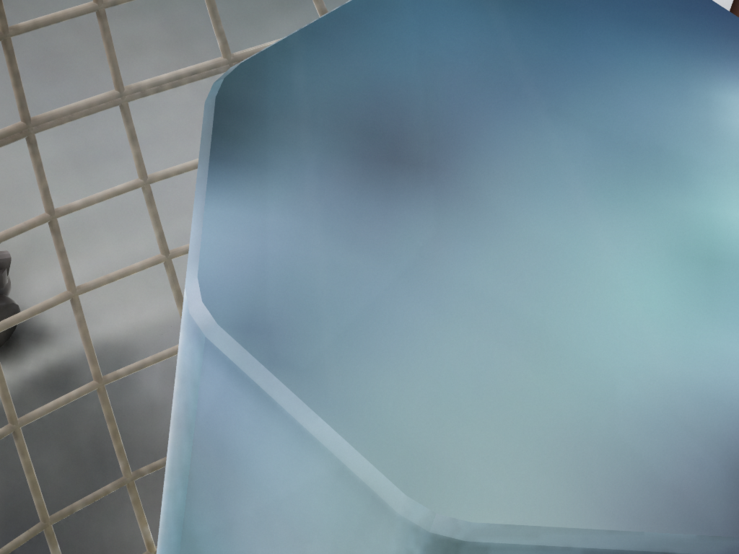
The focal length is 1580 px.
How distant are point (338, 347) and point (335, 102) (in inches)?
3.10

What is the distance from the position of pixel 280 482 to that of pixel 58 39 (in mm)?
1307

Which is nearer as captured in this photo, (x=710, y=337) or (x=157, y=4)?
(x=710, y=337)

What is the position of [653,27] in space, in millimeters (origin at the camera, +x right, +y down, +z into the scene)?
(78, -68, 434)

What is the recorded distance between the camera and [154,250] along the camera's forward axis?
56.36 inches

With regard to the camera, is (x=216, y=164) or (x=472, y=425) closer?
(x=472, y=425)

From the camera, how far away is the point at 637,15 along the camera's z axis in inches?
17.19

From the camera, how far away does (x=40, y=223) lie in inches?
25.54

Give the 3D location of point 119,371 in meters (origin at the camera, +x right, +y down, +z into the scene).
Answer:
(-0.110, 0.041, 0.694)

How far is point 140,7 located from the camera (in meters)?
1.647

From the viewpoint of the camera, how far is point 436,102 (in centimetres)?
40.6

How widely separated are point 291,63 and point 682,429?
0.464ft

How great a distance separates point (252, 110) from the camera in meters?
0.398

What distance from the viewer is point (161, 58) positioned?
62.97 inches

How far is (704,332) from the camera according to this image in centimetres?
36.5

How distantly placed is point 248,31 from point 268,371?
52.31 inches

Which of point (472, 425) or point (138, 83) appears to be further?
point (138, 83)

